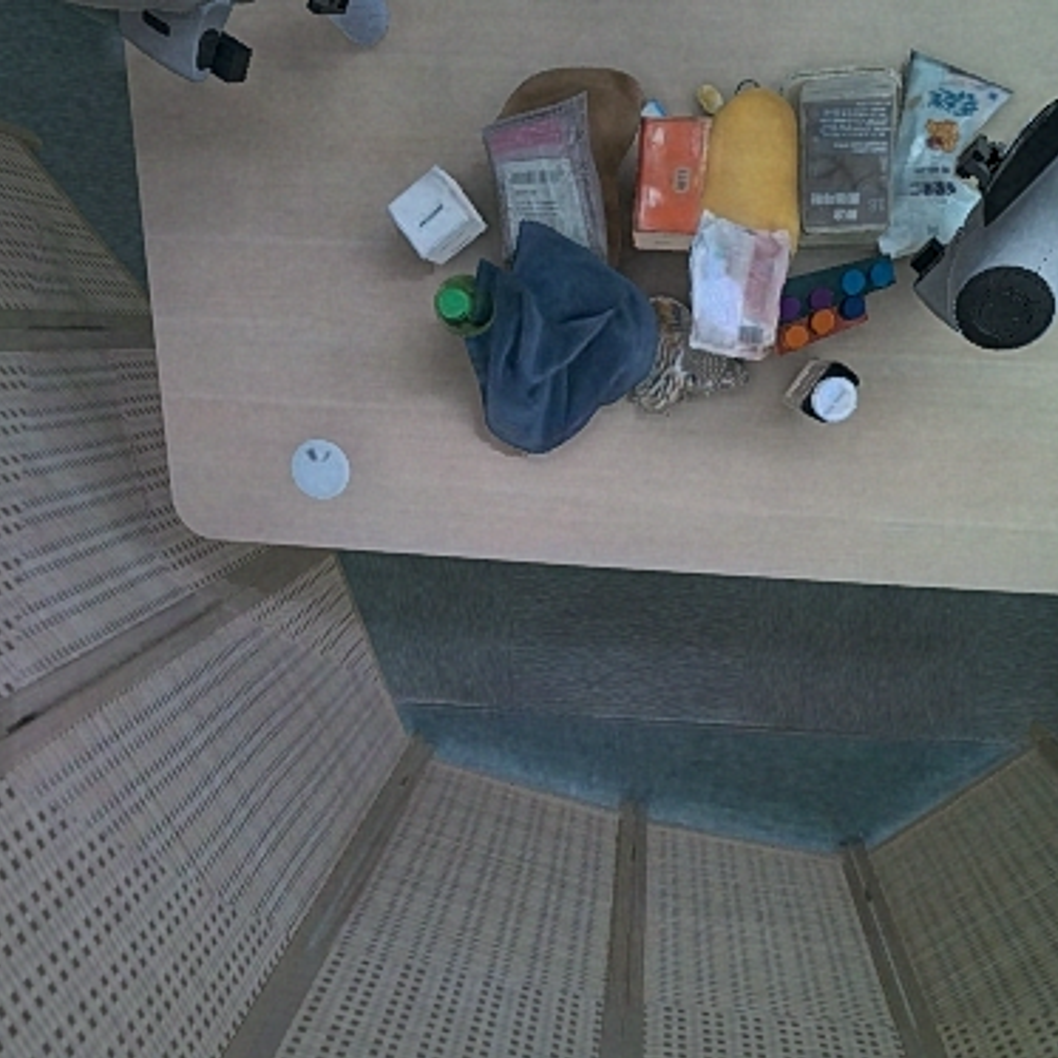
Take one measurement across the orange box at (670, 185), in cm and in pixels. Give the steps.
Physical size ≈ 13.2 cm
Opposite edges: (666, 249), (676, 116)
Apparent size = √((676 − 666)² + (249 − 116)²) = 133 px
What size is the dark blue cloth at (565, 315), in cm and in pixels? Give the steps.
Physical size ≈ 19.2 cm
Opposite edges: (482, 394), (615, 270)
Apparent size = √((615 − 482)² + (394 − 270)²) = 182 px
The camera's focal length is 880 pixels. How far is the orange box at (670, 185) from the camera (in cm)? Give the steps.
Distance = focal length × physical size / apparent size = 880 × 13.2 / 133 = 87.3 cm
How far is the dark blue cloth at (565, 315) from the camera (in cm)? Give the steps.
Distance = focal length × physical size / apparent size = 880 × 19.2 / 182 = 92.8 cm
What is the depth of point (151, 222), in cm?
100.7
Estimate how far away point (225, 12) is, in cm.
65.4
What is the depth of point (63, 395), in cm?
129.3
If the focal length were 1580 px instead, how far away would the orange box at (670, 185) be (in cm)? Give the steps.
Distance = focal length × physical size / apparent size = 1580 × 13.2 / 133 = 156.8 cm
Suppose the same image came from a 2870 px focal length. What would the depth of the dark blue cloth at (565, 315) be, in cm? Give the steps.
Distance = focal length × physical size / apparent size = 2870 × 19.2 / 182 = 302.8 cm
